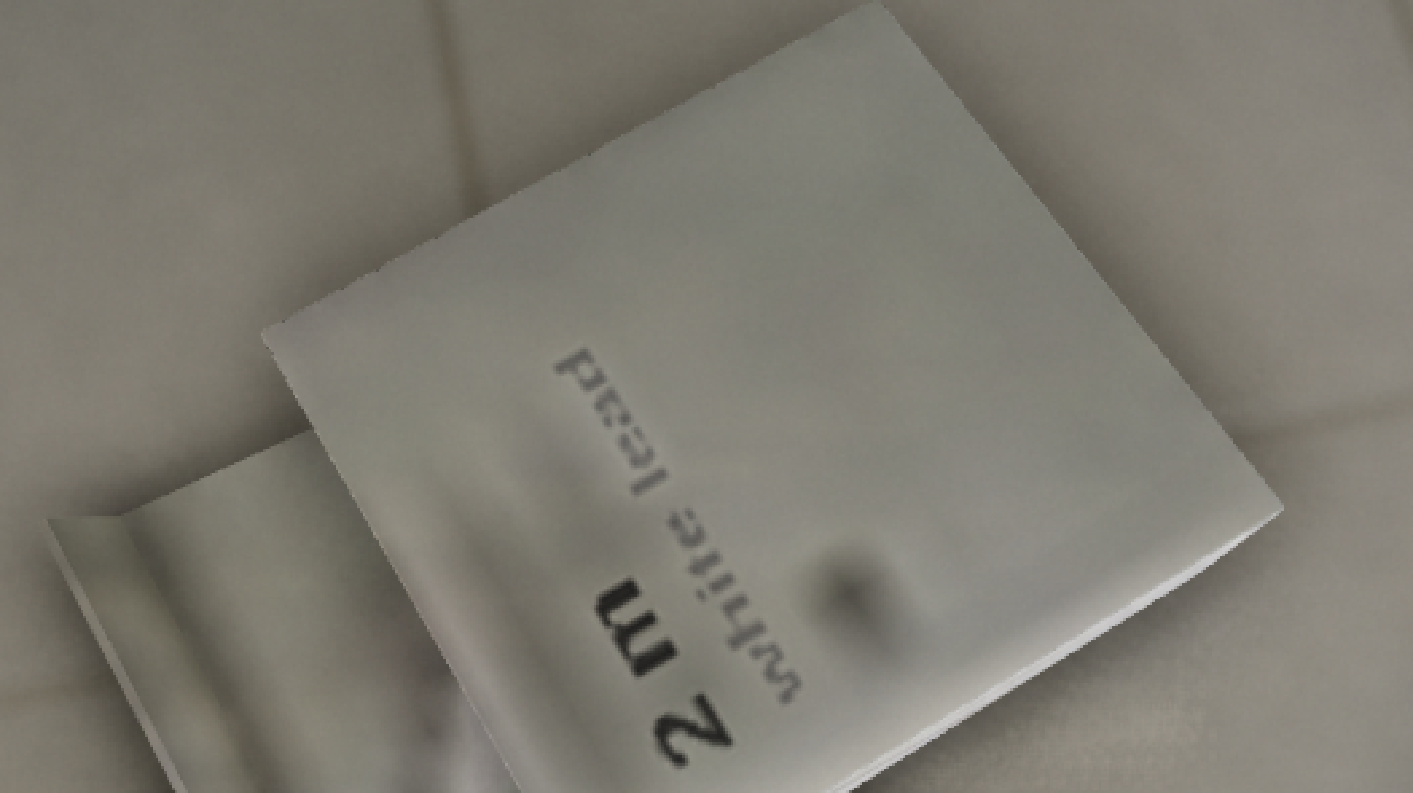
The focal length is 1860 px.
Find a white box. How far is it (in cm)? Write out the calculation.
Location: (753, 506)
Edges: (167, 772), (1092, 268)
Apparent size = √((1092 − 167)² + (772 − 268)²) = 1053 px
Physical size ≈ 10.6 cm
Distance = focal length × physical size / apparent size = 1860 × 10.6 / 1053 = 18.7 cm
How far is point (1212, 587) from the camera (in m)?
0.21
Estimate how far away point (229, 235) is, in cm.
23.0
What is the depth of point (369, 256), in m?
0.23
